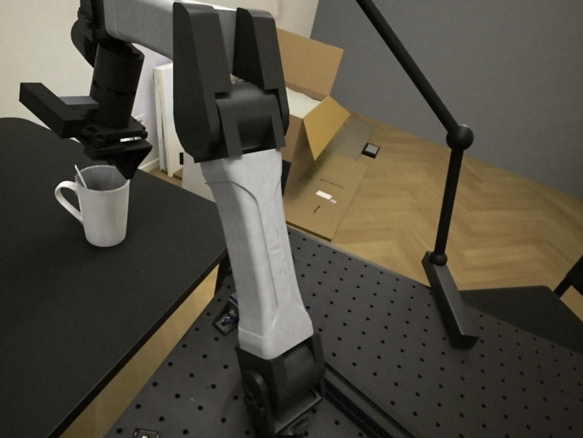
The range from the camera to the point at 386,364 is 57.6 cm.
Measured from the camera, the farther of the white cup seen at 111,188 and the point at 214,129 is the white cup seen at 111,188.
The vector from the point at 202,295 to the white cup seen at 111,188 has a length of 100.3 cm.
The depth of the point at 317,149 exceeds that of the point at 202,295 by 54.9 cm.
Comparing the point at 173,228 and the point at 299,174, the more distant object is the point at 299,174.
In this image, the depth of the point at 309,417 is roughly 44.8 cm.
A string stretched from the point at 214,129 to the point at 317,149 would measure 193.2 cm.
